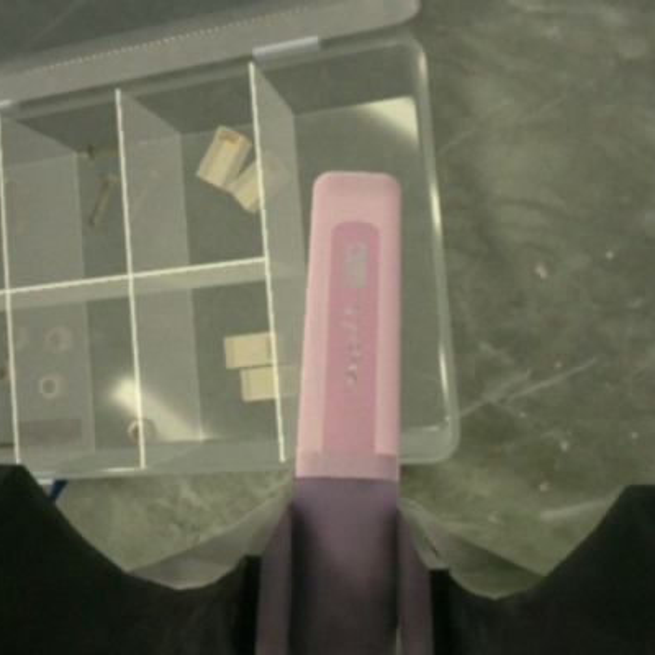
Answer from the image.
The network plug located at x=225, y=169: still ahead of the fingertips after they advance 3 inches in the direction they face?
Yes.
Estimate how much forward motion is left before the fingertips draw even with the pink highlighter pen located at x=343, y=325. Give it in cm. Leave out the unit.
2.6
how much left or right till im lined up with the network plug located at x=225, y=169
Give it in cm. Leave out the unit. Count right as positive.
-4.7
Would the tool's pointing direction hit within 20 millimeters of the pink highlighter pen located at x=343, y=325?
No.
